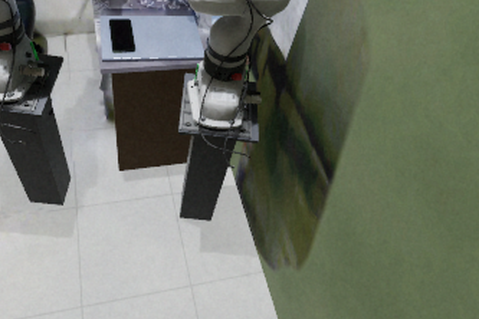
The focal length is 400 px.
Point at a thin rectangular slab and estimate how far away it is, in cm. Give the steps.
Location: (147, 39)
Edges: (101, 38), (199, 38)
Apparent span = 199 - 101 = 98 px
Actual span ≈ 32.6 cm
Depth = focal length * actual span / apparent span = 400 * 32.6 / 98 = 133.1 cm
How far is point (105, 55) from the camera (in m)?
1.263
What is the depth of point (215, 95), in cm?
110.0
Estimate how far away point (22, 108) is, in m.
1.110
